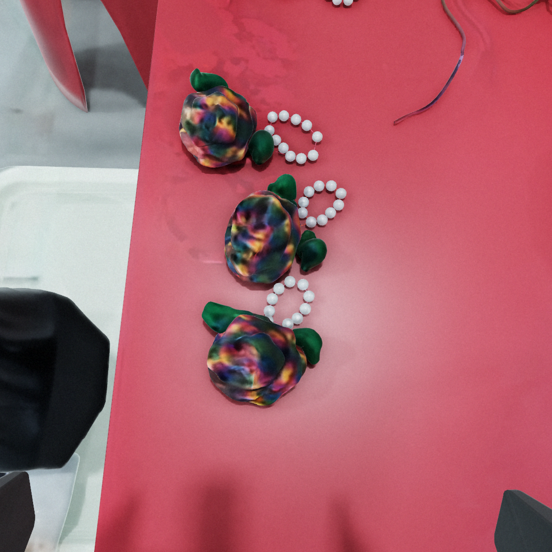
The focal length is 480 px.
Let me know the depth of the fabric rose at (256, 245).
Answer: 27.4 cm.
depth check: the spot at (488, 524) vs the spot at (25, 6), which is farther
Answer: The spot at (25, 6).
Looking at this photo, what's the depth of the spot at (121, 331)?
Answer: 28.6 cm.
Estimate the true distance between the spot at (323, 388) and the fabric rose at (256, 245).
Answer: 9.1 cm.
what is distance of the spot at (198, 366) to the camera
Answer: 28.1 cm.
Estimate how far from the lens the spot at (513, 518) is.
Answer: 9.7 cm.
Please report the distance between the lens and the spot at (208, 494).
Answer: 26.5 cm.
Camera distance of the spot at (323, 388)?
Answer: 28.0 cm.
